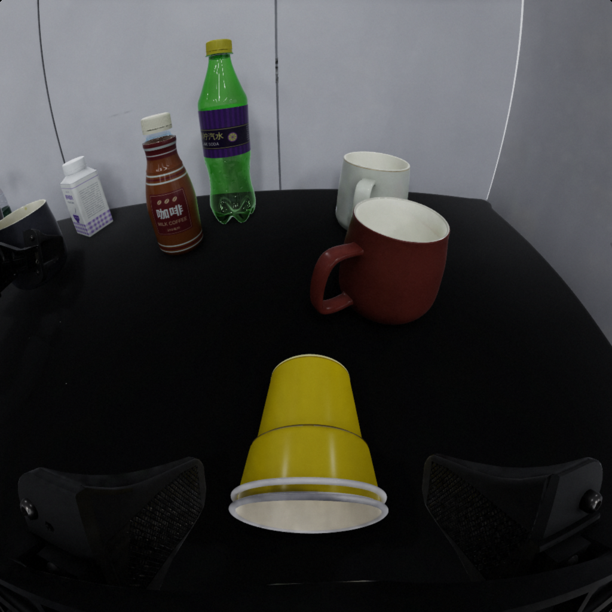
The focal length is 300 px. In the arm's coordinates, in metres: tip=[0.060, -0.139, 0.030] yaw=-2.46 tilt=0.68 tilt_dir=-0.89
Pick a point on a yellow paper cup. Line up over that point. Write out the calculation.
Yellow paper cup: at (287, 449)
Spot straight below the gripper: (309, 506)
Error right in the picture ≈ -0.010 m
Error up in the picture ≈ 0.017 m
Picture right, in the arm's axes = (cos(yaw), sin(yaw)) = (cos(-2.46), sin(-2.46)) = (-0.777, -0.630)
Picture up, in the arm's axes = (-sin(yaw), cos(yaw)) = (0.630, -0.777)
Move = error right * picture right + error up * picture up = -0.010 * (-0.777, -0.630) + 0.017 * (0.630, -0.777) = (0.018, -0.007) m
Goal = tip + move = (0.060, -0.139) + (0.018, -0.007) = (0.078, -0.146) m
Length of the move = sqrt(0.018^2 + (-0.007)^2) = 0.019 m
Lined up already (within 0.02 m)? 0.019 < 0.02, so yes
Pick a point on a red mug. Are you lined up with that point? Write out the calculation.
Red mug: at (376, 258)
Spot straight below the gripper: (309, 506)
Error right in the picture ≈ 0.048 m
Error up in the picture ≈ 0.149 m
Picture right, in the arm's axes = (cos(yaw), sin(yaw)) = (cos(-2.46), sin(-2.46)) = (-0.777, -0.630)
Picture up, in the arm's axes = (-sin(yaw), cos(yaw)) = (0.630, -0.777)
Move = error right * picture right + error up * picture up = 0.048 * (-0.777, -0.630) + 0.149 * (0.630, -0.777) = (0.057, -0.146) m
Goal = tip + move = (0.060, -0.139) + (0.057, -0.146) = (0.117, -0.285) m
Length of the move = sqrt(0.057^2 + (-0.146)^2) = 0.157 m
Lined up (within 0.02 m)? 0.157 >= 0.02, so no
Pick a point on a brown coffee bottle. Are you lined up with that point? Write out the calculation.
Brown coffee bottle: at (173, 185)
Spot straight below the gripper: (309, 506)
Error right in the picture ≈ -0.142 m
Error up in the picture ≈ 0.260 m
Picture right, in the arm's axes = (cos(yaw), sin(yaw)) = (cos(-2.46), sin(-2.46)) = (-0.777, -0.630)
Picture up, in the arm's axes = (-sin(yaw), cos(yaw)) = (0.630, -0.777)
Move = error right * picture right + error up * picture up = -0.142 * (-0.777, -0.630) + 0.260 * (0.630, -0.777) = (0.274, -0.113) m
Goal = tip + move = (0.060, -0.139) + (0.274, -0.113) = (0.334, -0.252) m
Length of the move = sqrt(0.274^2 + (-0.113)^2) = 0.296 m
Lined up (within 0.02 m)? 0.296 >= 0.02, so no
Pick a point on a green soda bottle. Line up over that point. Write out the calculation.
Green soda bottle: at (213, 102)
Spot straight below the gripper: (309, 506)
Error right in the picture ≈ -0.107 m
Error up in the picture ≈ 0.325 m
Picture right, in the arm's axes = (cos(yaw), sin(yaw)) = (cos(-2.46), sin(-2.46)) = (-0.777, -0.630)
Picture up, in the arm's axes = (-sin(yaw), cos(yaw)) = (0.630, -0.777)
Move = error right * picture right + error up * picture up = -0.107 * (-0.777, -0.630) + 0.325 * (0.630, -0.777) = (0.288, -0.185) m
Goal = tip + move = (0.060, -0.139) + (0.288, -0.185) = (0.348, -0.324) m
Length of the move = sqrt(0.288^2 + (-0.185)^2) = 0.342 m
Lined up already (within 0.02 m)? 0.342 >= 0.02, so no
